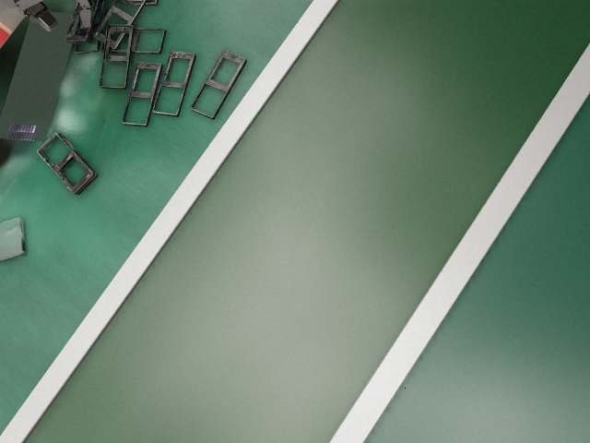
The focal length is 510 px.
* **the point at (433, 170) depth value:** 81.0 cm.
* **the point at (217, 305) depth value:** 82.9 cm.
* **the point at (463, 123) vs the point at (543, 427) closest:** The point at (543, 427).
* **range to the point at (565, 26):** 82.2 cm.
* **camera depth of the point at (301, 321):** 79.5 cm.
